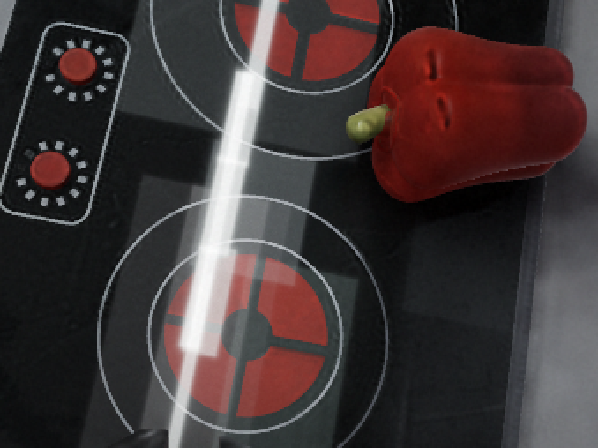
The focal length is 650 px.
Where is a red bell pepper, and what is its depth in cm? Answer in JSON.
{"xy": [485, 117], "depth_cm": 17.5}
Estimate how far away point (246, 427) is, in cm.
19.8
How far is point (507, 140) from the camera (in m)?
0.180
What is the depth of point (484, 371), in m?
0.208
